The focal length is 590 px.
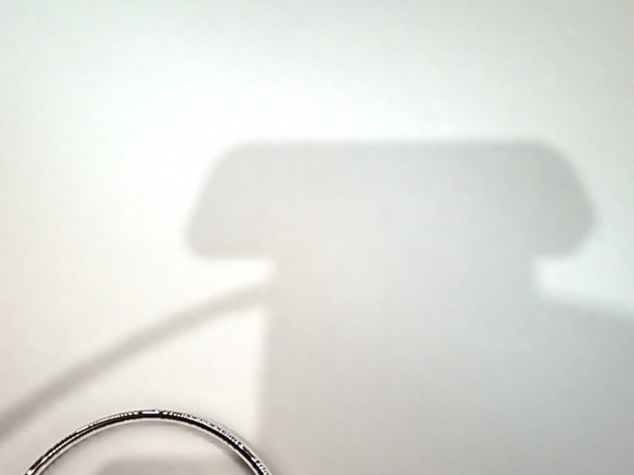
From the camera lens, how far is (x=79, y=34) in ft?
0.455

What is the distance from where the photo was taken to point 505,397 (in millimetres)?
109

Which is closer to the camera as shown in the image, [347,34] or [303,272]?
[303,272]

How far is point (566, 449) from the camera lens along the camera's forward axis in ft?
0.345

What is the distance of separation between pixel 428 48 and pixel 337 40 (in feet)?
0.070

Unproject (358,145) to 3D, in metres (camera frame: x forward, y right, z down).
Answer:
(0.129, 0.009, -0.020)

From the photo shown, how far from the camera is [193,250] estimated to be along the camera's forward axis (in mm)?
118

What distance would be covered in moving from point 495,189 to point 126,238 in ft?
0.254

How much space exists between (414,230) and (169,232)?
0.050 m

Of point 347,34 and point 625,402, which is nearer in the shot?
point 625,402

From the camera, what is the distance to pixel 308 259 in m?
0.118

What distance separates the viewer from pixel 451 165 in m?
0.127

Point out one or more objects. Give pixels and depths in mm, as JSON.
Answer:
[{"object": "thin metallic hoop", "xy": [110, 422], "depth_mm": 102}]

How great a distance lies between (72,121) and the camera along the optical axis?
0.129m

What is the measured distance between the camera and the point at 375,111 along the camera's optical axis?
13.2 centimetres

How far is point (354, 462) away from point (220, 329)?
3.5 cm

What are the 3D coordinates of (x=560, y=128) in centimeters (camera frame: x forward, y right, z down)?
(13.2, 5.3, -2.4)
